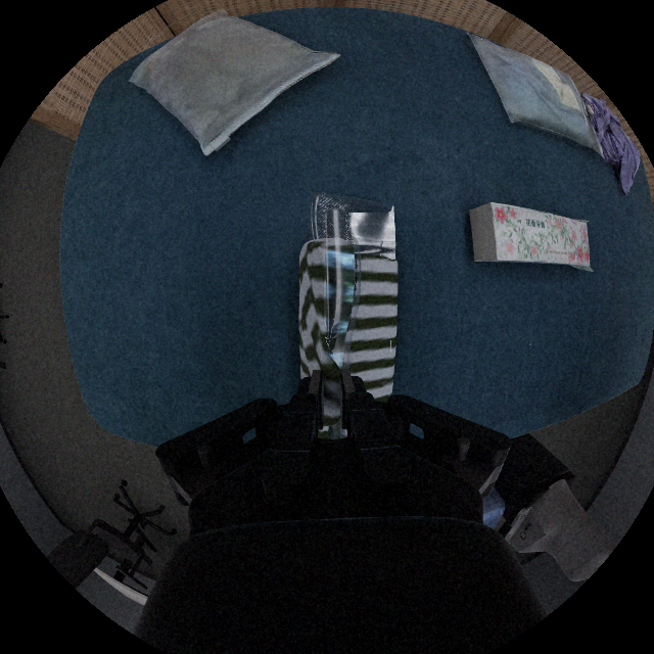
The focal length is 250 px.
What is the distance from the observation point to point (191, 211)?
0.226 metres

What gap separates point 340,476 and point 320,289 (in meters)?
0.109

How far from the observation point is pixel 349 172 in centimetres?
22.1

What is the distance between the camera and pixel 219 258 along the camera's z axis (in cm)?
23.8

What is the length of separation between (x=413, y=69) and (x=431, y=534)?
0.406 metres

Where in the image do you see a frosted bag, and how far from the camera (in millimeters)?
[209, 101], 172 millimeters

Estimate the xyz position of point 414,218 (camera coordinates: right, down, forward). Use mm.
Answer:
(90, -112, 231)

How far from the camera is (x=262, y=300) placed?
0.247m

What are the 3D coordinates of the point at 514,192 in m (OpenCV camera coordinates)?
(0.235, -0.169, 0.220)

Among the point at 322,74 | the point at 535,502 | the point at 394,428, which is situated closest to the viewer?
the point at 394,428

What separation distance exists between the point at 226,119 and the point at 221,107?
1.7 centimetres

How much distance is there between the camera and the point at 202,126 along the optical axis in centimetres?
18.3

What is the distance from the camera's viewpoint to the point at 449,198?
22.5 cm

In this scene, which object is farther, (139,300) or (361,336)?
(139,300)

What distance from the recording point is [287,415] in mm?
89

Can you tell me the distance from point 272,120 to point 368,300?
22.8cm

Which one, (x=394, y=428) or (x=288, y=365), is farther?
(x=288, y=365)

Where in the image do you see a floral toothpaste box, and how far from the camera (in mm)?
(543,245), 192 mm

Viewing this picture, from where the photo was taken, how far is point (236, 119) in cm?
18.7
